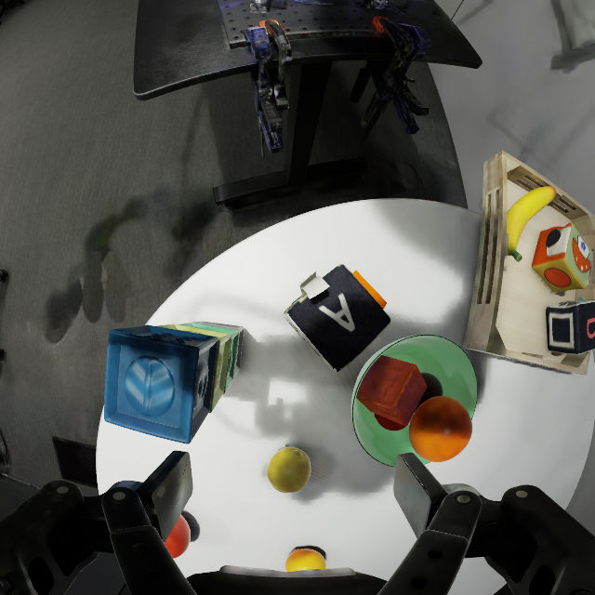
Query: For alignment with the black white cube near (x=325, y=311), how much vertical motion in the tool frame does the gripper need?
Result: up 2.7 inches
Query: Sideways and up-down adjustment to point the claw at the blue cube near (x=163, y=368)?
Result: left 2.7 inches and up 1.5 inches
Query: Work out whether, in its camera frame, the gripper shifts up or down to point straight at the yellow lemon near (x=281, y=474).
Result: down
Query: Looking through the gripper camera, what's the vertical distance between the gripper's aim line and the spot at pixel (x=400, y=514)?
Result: down 9.8 inches
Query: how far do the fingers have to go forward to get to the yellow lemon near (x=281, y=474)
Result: 7.4 inches
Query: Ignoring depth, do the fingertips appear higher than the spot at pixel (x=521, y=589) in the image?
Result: yes
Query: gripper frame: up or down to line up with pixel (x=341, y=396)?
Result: down
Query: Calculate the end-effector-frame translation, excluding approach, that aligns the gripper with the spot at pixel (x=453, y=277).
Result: right 8.6 inches and up 4.6 inches
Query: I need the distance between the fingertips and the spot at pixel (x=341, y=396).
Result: 9.9 inches
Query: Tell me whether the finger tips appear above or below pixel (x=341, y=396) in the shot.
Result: below
